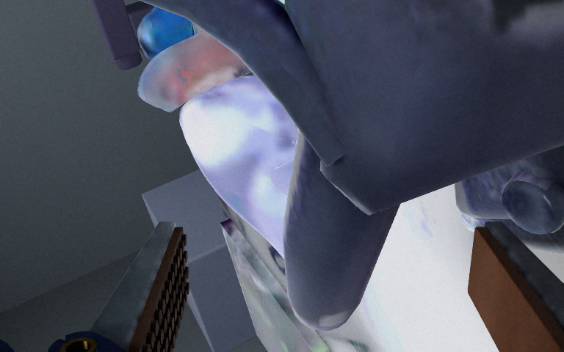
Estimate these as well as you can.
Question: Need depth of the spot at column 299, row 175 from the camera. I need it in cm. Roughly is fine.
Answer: The camera is 16 centimetres from the spot at column 299, row 175.

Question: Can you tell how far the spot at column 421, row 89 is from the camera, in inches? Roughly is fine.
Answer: The depth is 4 inches.

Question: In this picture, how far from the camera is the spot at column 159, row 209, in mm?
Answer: I'd say 2049 millimetres.

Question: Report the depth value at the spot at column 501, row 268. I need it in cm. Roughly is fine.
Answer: The camera is 14 centimetres from the spot at column 501, row 268.

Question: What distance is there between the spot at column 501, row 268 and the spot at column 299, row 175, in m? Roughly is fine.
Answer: Looks like 0.05 metres.

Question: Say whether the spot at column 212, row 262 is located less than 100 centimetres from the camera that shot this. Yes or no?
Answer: no

